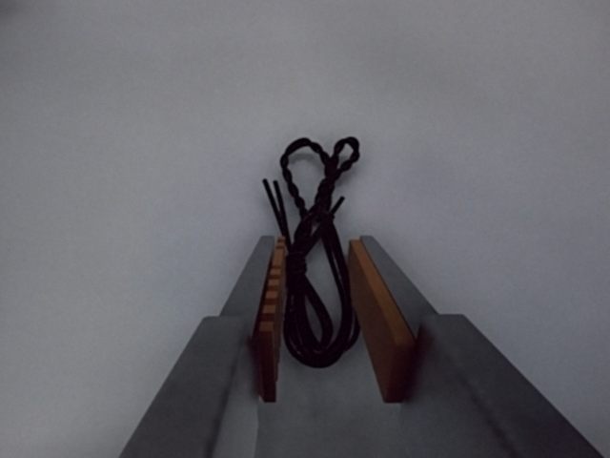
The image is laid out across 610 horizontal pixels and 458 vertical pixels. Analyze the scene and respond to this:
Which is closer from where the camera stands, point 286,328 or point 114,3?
point 286,328

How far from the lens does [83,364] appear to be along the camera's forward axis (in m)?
0.076

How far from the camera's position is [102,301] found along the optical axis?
0.080 metres

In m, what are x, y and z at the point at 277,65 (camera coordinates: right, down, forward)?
(-0.010, -0.062, 0.096)

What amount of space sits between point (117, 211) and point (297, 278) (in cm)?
6.4

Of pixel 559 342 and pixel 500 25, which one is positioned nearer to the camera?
pixel 559 342

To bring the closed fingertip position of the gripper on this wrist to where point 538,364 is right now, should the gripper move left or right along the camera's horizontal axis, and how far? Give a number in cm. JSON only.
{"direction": "right", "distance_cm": 6.8}

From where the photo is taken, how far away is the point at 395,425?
7.5 centimetres

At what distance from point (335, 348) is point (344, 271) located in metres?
0.021

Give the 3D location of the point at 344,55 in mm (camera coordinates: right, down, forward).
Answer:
(15, -66, 97)

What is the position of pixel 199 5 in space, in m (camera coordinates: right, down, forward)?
(-0.042, -0.088, 0.100)

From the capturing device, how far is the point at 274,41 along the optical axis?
98mm

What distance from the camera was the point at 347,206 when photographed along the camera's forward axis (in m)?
0.086

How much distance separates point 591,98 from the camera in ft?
0.313

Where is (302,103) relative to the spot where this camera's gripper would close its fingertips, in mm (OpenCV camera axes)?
(-4, -55, 17)

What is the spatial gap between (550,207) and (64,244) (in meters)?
0.163

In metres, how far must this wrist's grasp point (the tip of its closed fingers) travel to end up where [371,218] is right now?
0.025

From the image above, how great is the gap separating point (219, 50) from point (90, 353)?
0.112 m

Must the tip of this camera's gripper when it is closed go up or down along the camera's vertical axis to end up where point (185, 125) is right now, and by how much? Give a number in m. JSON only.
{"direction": "up", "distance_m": 0.046}

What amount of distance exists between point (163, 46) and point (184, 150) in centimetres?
4.4

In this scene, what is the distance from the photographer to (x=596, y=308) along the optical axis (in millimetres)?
82

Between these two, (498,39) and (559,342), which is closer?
(559,342)

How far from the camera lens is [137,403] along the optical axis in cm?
7.5

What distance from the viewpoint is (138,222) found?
0.276 ft

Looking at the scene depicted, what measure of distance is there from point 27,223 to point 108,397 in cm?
6.2
